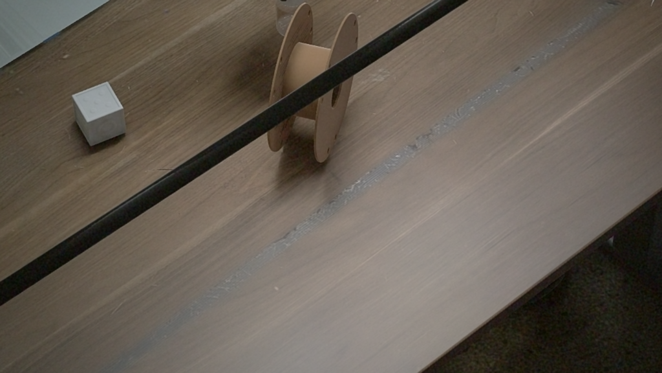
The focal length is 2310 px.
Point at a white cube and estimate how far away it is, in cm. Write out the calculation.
Pixel: (103, 107)
Edge pixels: (89, 88), (109, 138)
Apparent size = sqrt((109 - 89)**2 + (138 - 88)**2) = 54 px
Physical size ~ 7.2 cm
Distance from the camera = focal length * physical size / apparent size = 2310 * 7.2 / 54 = 308.0 cm
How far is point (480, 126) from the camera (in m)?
3.10
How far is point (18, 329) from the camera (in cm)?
291.2
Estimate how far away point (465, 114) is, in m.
3.12
